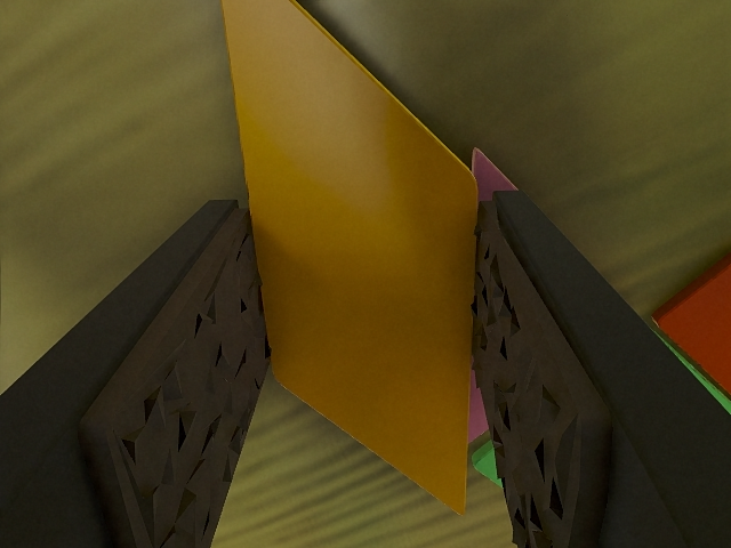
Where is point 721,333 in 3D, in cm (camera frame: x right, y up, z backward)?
(6.0, -1.0, -9.7)

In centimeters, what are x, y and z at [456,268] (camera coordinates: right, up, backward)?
(1.2, 0.1, -7.7)

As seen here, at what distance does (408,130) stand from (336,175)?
0.01 meters

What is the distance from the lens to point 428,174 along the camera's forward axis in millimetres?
72

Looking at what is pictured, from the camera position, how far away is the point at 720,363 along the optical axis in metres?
0.10

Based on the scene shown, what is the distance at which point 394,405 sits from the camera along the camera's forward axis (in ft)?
0.29

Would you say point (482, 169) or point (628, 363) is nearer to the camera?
point (628, 363)

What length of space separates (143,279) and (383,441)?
50 millimetres

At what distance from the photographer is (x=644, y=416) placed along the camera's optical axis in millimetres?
35

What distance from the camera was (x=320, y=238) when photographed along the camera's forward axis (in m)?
0.08

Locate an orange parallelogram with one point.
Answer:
(384,312)

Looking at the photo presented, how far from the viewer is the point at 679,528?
0.03m

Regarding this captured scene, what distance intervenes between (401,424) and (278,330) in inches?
0.97

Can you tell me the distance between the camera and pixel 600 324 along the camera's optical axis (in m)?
0.04

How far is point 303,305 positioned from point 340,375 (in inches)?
0.50

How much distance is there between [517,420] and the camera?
0.05 metres

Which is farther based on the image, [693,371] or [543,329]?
[693,371]

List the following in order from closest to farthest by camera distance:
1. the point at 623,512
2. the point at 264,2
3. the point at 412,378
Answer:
the point at 623,512, the point at 264,2, the point at 412,378
